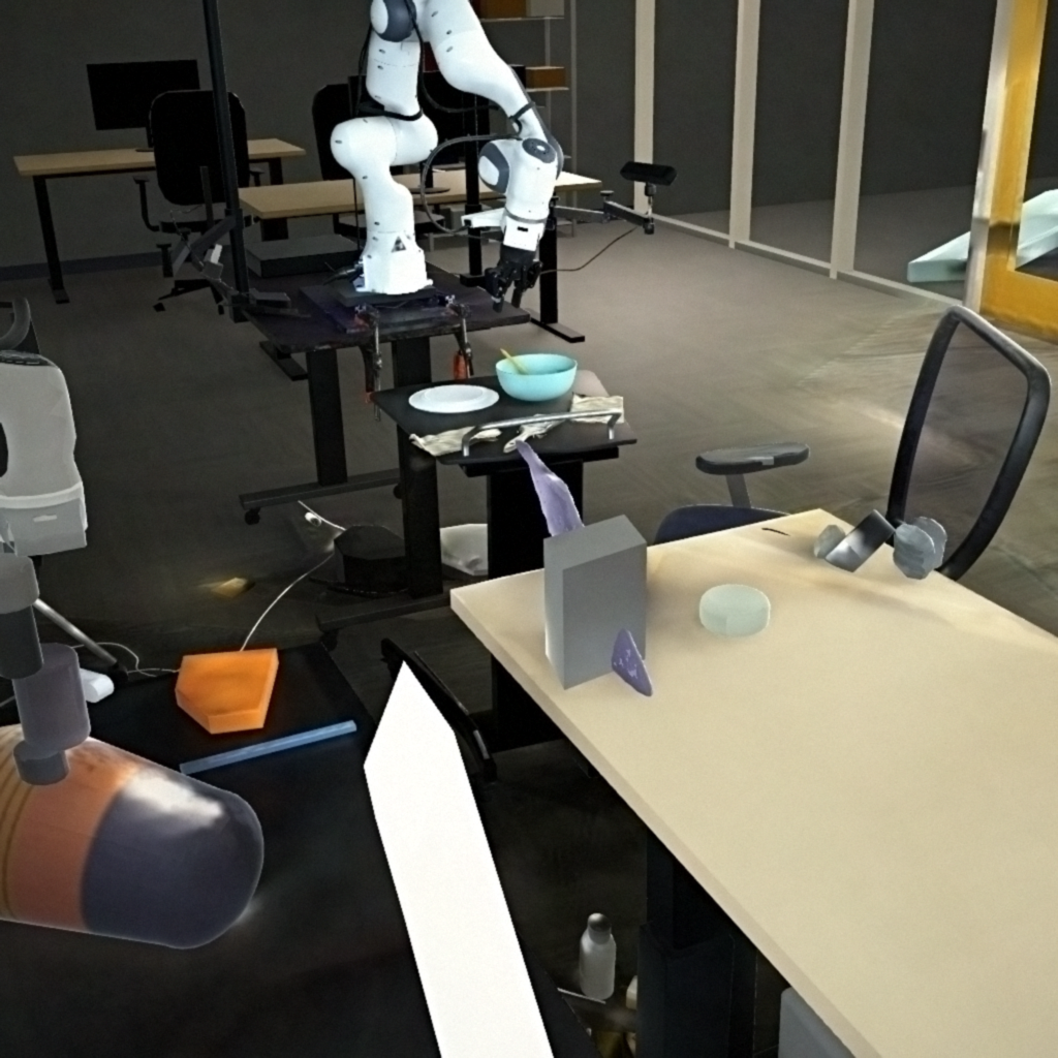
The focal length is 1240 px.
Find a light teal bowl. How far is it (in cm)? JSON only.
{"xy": [560, 375], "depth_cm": 257.9}
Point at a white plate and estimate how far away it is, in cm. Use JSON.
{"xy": [467, 394], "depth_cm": 264.8}
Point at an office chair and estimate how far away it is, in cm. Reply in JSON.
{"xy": [963, 469], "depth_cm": 226.8}
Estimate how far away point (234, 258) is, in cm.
305.8
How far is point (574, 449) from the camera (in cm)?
235.5
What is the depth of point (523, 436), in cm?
239.2
